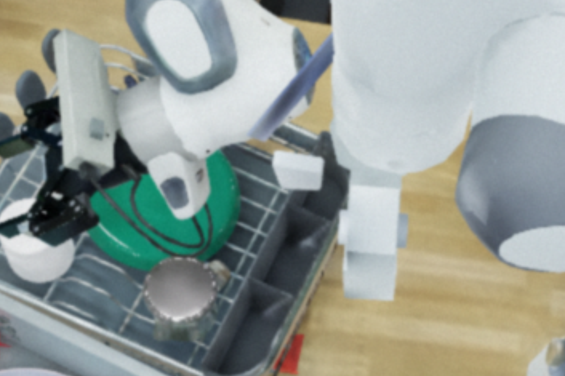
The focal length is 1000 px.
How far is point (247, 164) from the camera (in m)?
1.221
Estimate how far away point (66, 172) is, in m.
0.951
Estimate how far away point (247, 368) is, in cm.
110.8
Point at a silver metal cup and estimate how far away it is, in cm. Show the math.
Pixel: (189, 306)
Edge pixels: (144, 298), (216, 298)
Size in the image = 216 - 144 = 72 px
Physical size ≈ 7.4 cm
Depth = focal length × physical size / size in the image = 1000 × 7.4 / 72 = 102.8 cm
